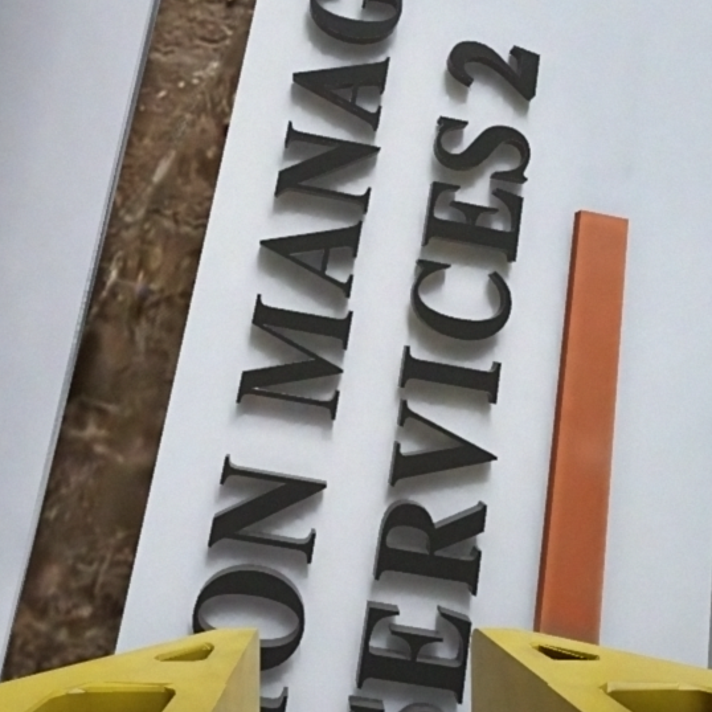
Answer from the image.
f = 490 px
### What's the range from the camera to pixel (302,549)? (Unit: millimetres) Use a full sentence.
The z-distance from the camera to pixel (302,549) is 115 mm.

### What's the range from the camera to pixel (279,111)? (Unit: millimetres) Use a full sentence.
The z-distance from the camera to pixel (279,111) is 111 mm.

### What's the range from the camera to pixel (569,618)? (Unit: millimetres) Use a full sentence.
The z-distance from the camera to pixel (569,618) is 125 mm.

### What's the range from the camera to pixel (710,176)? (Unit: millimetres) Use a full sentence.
The z-distance from the camera to pixel (710,176) is 128 mm.

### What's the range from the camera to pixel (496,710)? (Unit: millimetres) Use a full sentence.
The z-distance from the camera to pixel (496,710) is 67 mm.

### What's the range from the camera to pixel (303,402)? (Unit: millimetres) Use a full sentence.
The z-distance from the camera to pixel (303,402) is 113 mm.

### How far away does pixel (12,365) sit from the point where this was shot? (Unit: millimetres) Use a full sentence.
Pixel (12,365) appears at a camera distance of 141 mm.

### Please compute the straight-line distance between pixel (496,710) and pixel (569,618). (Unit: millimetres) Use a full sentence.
The 3D distance between pixel (496,710) and pixel (569,618) comes to 67 mm.

